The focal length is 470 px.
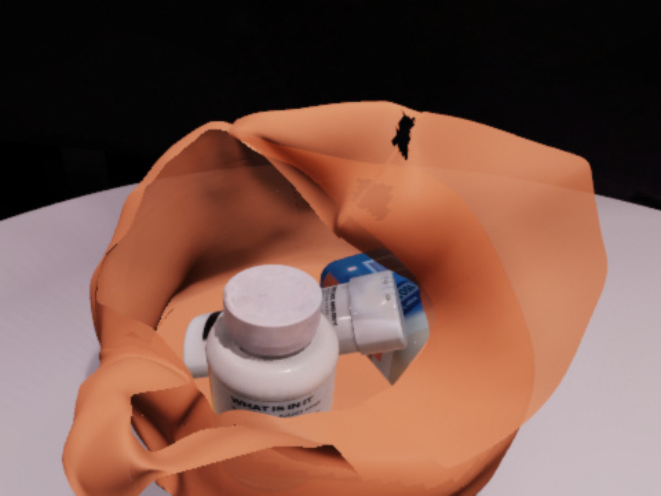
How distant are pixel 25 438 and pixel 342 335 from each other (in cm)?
16.9

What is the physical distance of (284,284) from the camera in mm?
190

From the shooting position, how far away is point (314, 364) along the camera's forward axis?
183 millimetres

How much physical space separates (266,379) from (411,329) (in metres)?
0.105

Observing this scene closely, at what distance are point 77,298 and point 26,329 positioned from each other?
0.128ft

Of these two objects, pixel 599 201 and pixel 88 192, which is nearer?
pixel 599 201

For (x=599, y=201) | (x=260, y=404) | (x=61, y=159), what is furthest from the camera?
(x=61, y=159)

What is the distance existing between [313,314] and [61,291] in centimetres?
23.7

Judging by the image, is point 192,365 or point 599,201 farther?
point 599,201

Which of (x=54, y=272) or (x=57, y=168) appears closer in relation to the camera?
(x=54, y=272)

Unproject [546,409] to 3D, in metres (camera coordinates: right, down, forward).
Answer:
(0.118, 0.090, 0.274)

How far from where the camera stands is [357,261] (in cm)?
31.1

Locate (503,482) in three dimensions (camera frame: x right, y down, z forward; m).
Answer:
(0.081, 0.112, 0.234)

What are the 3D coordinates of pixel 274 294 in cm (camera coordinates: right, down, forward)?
(-2.2, 1.8, 18.4)

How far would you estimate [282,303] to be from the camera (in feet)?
0.590

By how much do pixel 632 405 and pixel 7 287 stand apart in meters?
0.409

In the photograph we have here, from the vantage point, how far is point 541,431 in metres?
0.261

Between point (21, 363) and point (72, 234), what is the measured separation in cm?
14.9

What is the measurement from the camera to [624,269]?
0.404 m

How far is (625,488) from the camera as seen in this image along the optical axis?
23.9cm

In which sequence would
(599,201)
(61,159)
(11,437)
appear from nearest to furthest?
1. (11,437)
2. (599,201)
3. (61,159)

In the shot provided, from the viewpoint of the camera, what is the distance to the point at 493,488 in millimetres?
231

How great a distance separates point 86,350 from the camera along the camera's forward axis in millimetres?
279
